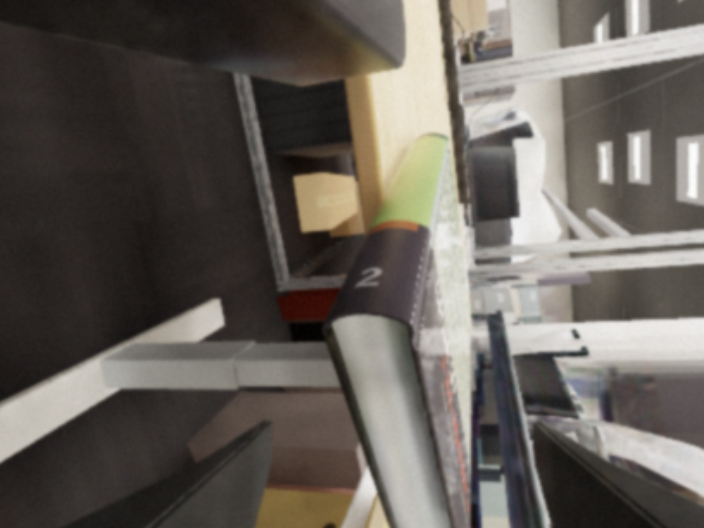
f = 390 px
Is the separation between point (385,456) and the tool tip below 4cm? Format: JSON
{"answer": false}
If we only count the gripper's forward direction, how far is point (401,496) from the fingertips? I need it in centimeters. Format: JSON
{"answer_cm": 7.0}
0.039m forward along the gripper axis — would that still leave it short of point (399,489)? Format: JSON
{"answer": true}
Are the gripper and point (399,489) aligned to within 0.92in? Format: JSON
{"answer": false}
